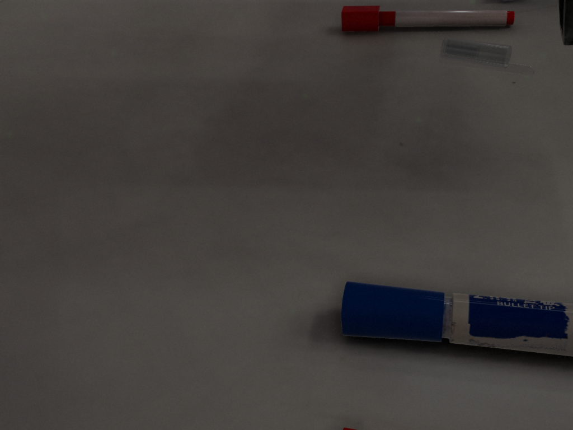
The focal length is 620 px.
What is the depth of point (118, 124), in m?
0.333
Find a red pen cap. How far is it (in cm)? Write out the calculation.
Location: (362, 15)
Edge pixels: (341, 19), (394, 17)
Size in the image = sqrt((394 - 341)^2 + (19 - 17)^2) = 53 px
True size ≈ 3.4 cm
Distance = focal length * true size / size in the image = 620 * 3.4 / 53 = 39.8 cm
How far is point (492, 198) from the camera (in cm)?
24.9
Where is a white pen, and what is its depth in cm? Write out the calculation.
Location: (498, 18)
Edge pixels: (395, 18), (514, 17)
Size in the image = sqrt((514 - 395)^2 + (18 - 17)^2) = 119 px
True size ≈ 7.1 cm
Distance = focal length * true size / size in the image = 620 * 7.1 / 119 = 37.0 cm
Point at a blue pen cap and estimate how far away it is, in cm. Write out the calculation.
Location: (409, 306)
Edge pixels: (341, 308), (443, 314)
Size in the image = sqrt((443 - 341)^2 + (314 - 308)^2) = 102 px
True size ≈ 3.0 cm
Distance = focal length * true size / size in the image = 620 * 3.0 / 102 = 18.2 cm
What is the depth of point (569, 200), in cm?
24.3
